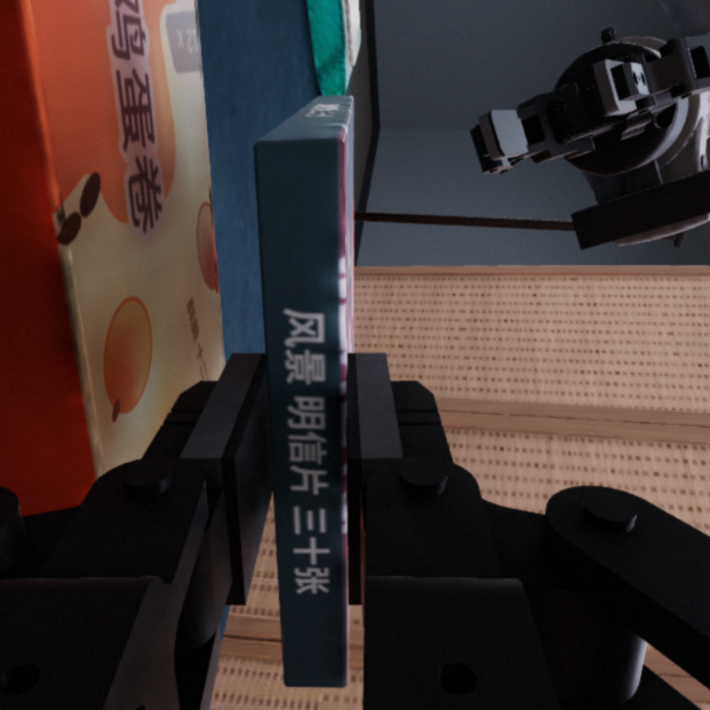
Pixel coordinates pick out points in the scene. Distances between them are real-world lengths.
- the spot at (398, 607) distance from the spot at (39, 286): 0.115 m
- the spot at (317, 303) depth value: 0.096 m
- the spot at (508, 512) vs the spot at (39, 286) nearer camera: the spot at (508, 512)
- the spot at (651, 419) distance from lens: 1.301 m
- Euclidean distance the spot at (508, 512) to the spot at (158, 409): 0.128 m
